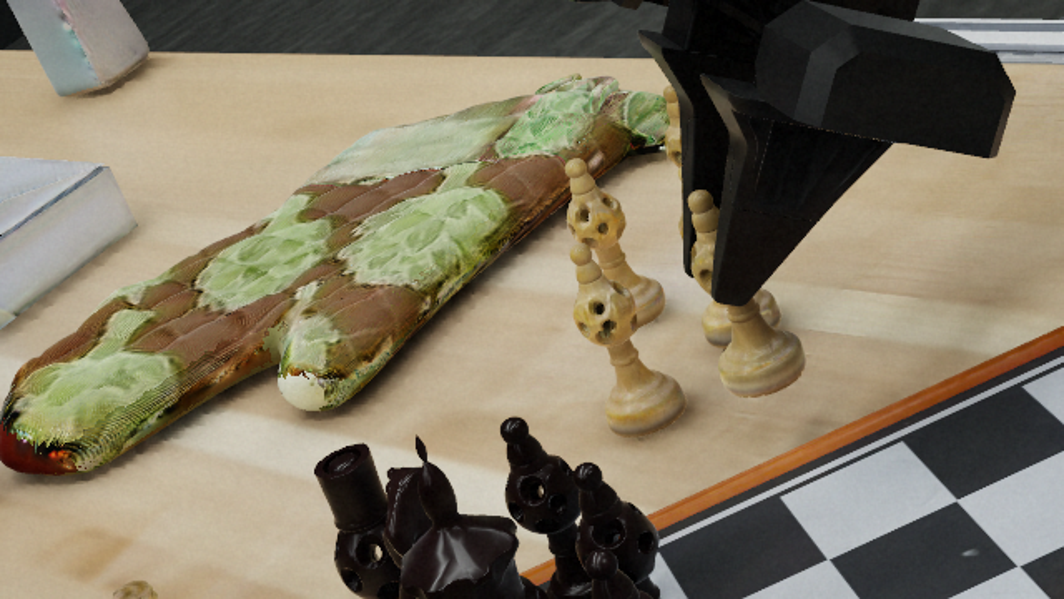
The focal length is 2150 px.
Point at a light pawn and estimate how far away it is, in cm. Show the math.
Location: (753, 348)
Edge pixels: (762, 316), (762, 395)
Apparent size = 395 - 316 = 79 px
Real size ~ 2.5 cm
Distance = focal length * real size / apparent size = 2150 * 2.5 / 79 = 68.0 cm
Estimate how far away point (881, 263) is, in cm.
78.4
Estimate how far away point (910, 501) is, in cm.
60.6
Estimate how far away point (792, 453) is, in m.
0.651
